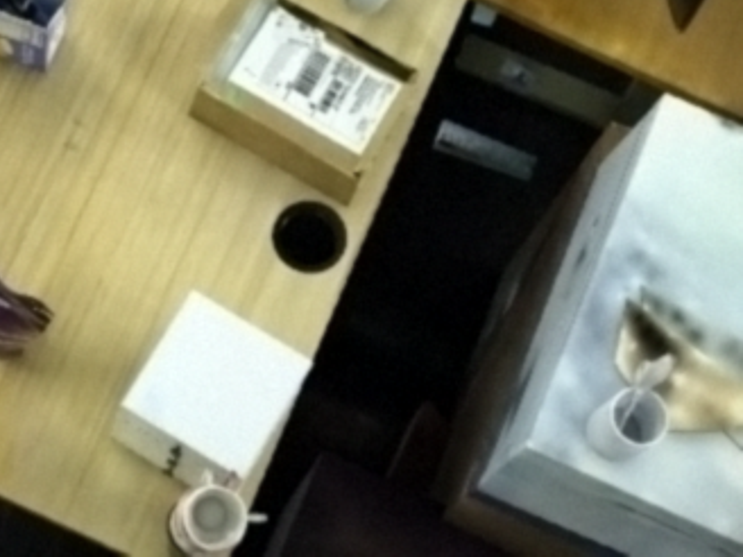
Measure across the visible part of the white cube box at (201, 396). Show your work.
Actual size: about 16.4 cm
Opposite edges: (145, 362), (269, 437)
Size in pixels = sqrt((269 - 145)^2 + (437 - 362)^2) = 145 px
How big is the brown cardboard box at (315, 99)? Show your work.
Actual size: about 25.4 cm
Opposite edges: (206, 35), (386, 141)
Size in pixels = sqrt((386 - 206)^2 + (141 - 35)^2) = 209 px
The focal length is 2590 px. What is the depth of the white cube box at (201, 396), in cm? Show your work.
Depth = focal length * actual size / size in pixels = 2590 * 16.4 / 145 = 292.9 cm
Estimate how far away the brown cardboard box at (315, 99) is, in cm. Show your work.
Depth = focal length * actual size / size in pixels = 2590 * 25.4 / 209 = 314.8 cm
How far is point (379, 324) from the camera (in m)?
4.066
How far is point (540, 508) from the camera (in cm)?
317.8
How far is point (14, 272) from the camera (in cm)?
318.3
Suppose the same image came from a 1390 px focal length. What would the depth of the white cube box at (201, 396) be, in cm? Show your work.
Depth = focal length * actual size / size in pixels = 1390 * 16.4 / 145 = 157.2 cm
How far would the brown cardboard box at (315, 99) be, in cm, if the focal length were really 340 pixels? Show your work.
Depth = focal length * actual size / size in pixels = 340 * 25.4 / 209 = 41.3 cm
